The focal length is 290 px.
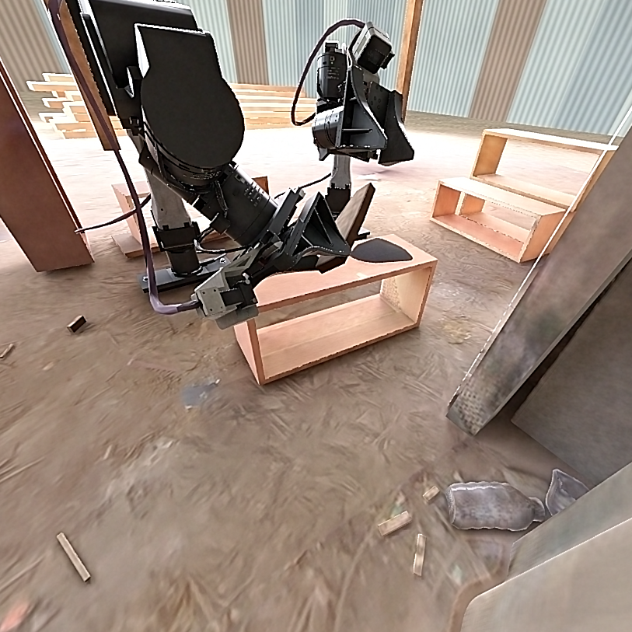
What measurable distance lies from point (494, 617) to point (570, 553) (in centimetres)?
9.9

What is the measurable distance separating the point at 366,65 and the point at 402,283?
0.351 meters

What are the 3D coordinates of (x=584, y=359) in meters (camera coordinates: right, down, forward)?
(0.315, 0.052, 0.309)

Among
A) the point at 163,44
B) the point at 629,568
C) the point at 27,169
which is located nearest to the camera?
the point at 629,568

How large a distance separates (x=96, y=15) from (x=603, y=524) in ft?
1.594

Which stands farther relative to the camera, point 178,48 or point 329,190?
point 329,190

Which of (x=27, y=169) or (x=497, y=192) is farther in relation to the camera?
(x=497, y=192)

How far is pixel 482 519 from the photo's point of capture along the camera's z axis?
29.4 centimetres

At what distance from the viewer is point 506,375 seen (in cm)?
31.9

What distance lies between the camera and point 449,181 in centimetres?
103.4

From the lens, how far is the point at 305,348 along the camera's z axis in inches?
21.13

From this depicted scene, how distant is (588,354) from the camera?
0.998 feet

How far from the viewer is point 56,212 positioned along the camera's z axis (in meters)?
0.701

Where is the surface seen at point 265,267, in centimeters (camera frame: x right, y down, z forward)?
(-4.3, -4.3, 28.8)

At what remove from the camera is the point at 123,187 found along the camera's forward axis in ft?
2.626

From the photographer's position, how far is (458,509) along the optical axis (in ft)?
0.983

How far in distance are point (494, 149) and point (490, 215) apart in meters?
0.227
